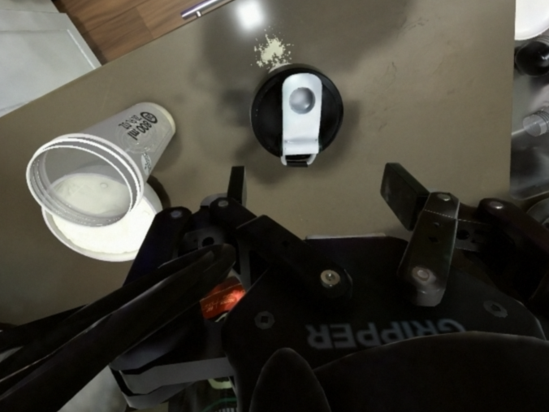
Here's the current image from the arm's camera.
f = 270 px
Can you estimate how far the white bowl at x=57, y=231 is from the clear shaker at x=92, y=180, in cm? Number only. 17.9
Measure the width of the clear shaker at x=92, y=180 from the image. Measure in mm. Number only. 95
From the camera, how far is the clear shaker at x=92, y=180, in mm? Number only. 315
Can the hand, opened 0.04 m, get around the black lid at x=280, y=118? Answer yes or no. No.
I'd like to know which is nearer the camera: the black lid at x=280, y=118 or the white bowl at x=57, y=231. black lid
